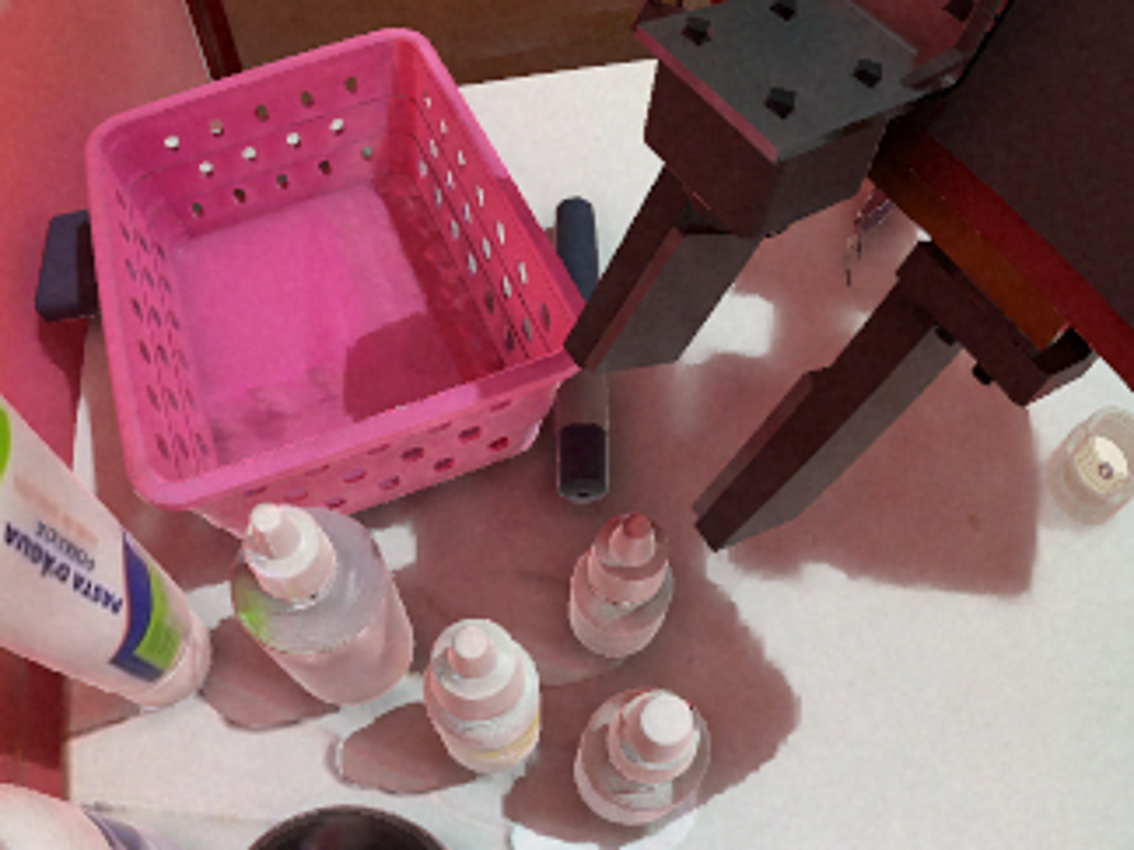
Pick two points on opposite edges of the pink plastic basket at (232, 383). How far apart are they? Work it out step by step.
Real size ≈ 12.3 cm
Edge pixels: (109, 355), (535, 213)
Size in pixels = √((535 - 109)² + (355 - 213)²) = 449 px
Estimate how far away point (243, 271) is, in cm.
33.1
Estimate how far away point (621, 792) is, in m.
0.18
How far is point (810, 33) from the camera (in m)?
0.11
